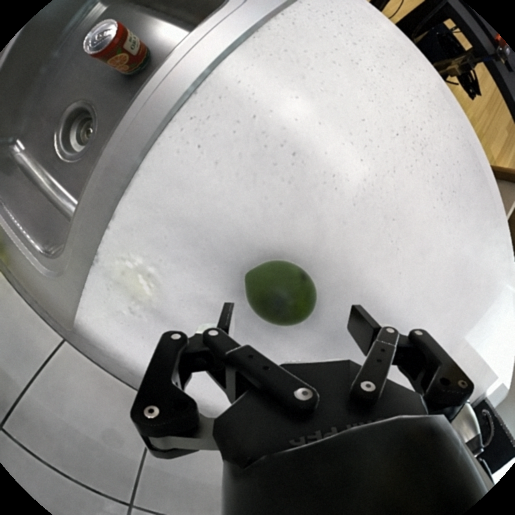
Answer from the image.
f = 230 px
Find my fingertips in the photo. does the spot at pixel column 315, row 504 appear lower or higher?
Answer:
Lower.
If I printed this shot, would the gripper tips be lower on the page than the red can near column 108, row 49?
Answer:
Yes.
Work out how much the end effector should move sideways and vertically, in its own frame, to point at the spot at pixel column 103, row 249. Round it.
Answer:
20 centimetres to the left, then 4 centimetres up.
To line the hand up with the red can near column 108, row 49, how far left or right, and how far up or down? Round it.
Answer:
21 centimetres to the left, then 29 centimetres up.
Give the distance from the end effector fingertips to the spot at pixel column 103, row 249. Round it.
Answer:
21 centimetres.
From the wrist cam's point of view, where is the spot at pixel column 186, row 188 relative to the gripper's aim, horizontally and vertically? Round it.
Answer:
9 centimetres to the left, then 9 centimetres up.
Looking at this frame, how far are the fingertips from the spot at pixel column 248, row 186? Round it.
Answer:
11 centimetres.
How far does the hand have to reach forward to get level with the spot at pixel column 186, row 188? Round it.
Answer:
5 centimetres.
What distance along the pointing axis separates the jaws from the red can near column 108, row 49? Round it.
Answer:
5 centimetres.
